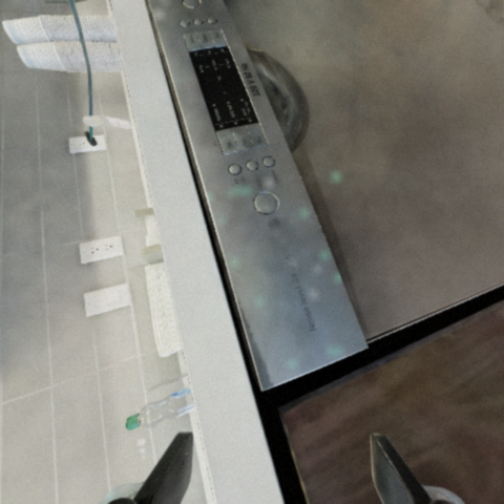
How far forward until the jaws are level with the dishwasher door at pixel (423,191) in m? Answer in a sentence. The axial distance from the jaws to the dishwasher door at pixel (423,191) is 0.129 m.
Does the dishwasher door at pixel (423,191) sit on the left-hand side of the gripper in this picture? no
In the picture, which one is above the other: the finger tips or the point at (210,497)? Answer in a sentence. In the picture, the finger tips are above the point at (210,497).
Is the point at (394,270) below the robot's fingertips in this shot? No.
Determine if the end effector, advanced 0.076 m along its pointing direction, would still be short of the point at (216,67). yes
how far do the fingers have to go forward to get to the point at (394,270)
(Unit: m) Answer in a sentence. For the fingertips to be even with the point at (394,270), the arm must advance 0.092 m.
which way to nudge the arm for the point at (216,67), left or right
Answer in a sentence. Relative to the end effector, the point at (216,67) falls on the left.
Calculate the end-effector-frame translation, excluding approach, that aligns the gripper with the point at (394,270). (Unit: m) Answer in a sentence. The sideways and vertical offset from the gripper's axis to the point at (394,270) is 0.112 m to the right and 0.093 m up.
